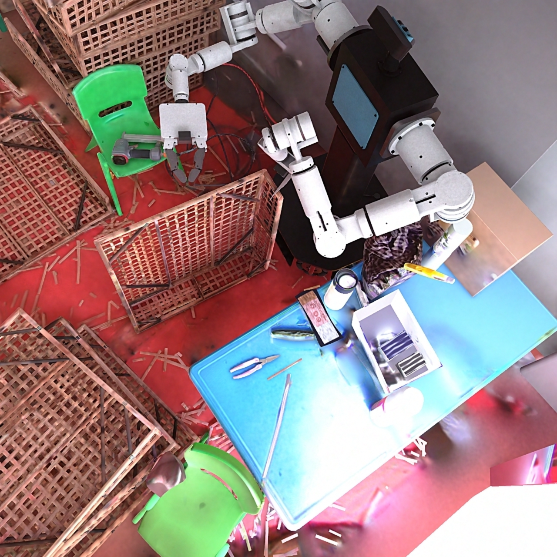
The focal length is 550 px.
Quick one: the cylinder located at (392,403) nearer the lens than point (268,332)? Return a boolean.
True
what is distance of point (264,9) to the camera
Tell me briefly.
Looks like 6.4 feet.
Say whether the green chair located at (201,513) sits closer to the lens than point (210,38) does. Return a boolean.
True
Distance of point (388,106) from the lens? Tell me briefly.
5.0 feet.
